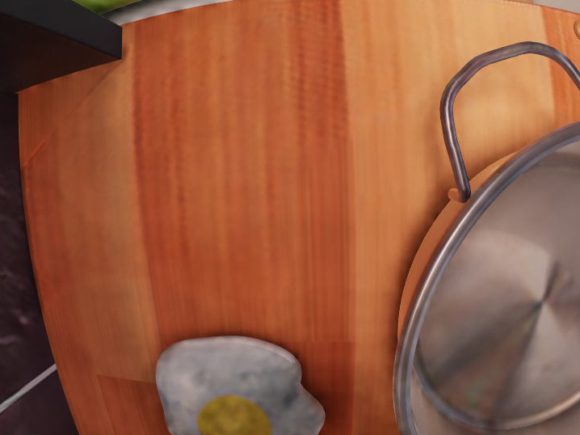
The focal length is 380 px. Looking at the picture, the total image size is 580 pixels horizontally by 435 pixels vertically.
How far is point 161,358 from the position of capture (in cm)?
10.2

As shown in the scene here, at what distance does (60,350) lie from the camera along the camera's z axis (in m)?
0.113

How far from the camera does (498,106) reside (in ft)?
0.280

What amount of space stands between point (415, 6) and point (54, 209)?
0.123 metres

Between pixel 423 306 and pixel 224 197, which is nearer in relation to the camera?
pixel 423 306

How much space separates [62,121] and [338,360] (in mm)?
111

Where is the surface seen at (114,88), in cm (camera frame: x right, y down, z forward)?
(-5.1, -3.8, 9.7)

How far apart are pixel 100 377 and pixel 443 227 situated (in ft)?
0.390

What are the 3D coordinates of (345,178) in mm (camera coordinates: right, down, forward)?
(14, -10, 93)

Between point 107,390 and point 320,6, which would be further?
point 107,390

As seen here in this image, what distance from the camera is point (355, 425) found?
102mm

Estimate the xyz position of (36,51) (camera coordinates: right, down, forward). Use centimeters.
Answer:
(-6.3, -4.3, 7.3)

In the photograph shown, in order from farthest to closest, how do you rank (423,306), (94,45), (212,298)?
(212,298) > (94,45) > (423,306)

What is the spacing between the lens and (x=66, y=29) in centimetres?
7.0

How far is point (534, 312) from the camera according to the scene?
0.290ft

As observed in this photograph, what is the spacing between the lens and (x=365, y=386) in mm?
100

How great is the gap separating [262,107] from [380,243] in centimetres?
4.6

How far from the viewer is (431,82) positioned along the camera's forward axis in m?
0.087

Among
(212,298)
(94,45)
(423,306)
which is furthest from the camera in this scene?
(212,298)

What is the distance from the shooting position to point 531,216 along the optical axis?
85 mm

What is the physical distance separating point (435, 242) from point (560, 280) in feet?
0.163

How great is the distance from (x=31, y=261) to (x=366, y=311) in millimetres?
112

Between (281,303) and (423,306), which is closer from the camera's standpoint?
(423,306)
